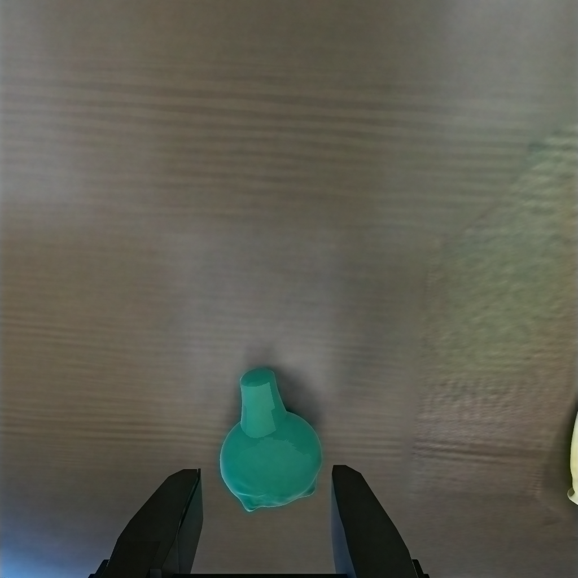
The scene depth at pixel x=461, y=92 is 0.099 m.
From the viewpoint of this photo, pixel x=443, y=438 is 0.155 m away.
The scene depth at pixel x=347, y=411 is 0.150 m.
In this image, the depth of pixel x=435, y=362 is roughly 0.138 m.
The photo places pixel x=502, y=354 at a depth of 0.136 m.
